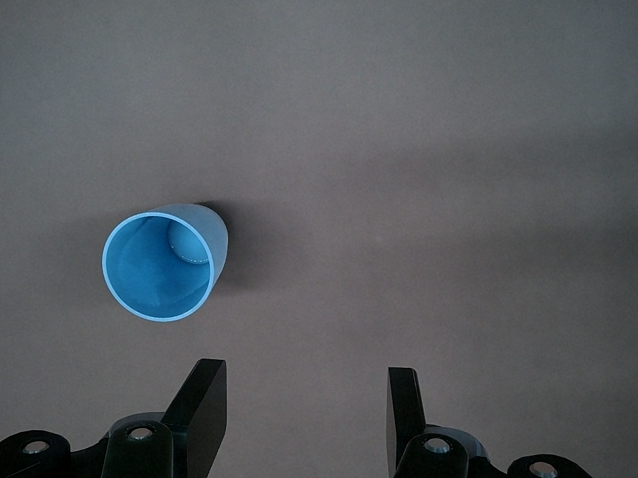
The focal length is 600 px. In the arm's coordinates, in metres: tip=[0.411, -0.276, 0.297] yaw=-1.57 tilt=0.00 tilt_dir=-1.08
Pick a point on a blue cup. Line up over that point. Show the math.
Blue cup: at (155, 281)
Where the gripper would land: (341, 200)
Gap right in the picture: about -0.144 m
Gap up in the picture: about -0.059 m
Picture right, in the arm's axes = (cos(yaw), sin(yaw)) = (cos(-1.57), sin(-1.57)) = (0.001, -1.000)
Picture up, in the arm's axes = (-sin(yaw), cos(yaw)) = (1.000, 0.001)
Move = gap right * picture right + gap up * picture up = -0.144 * (0.001, -1.000) + (-0.059) * (1.000, 0.001) = (-0.059, 0.144) m
New position = tip + move = (0.411, -0.276) + (-0.059, 0.144) = (0.352, -0.132) m
Distance to move = sqrt((-0.059)^2 + 0.144^2) = 0.156 m
Lined up to begin with (within 0.02 m)? 0.156 >= 0.02, so no
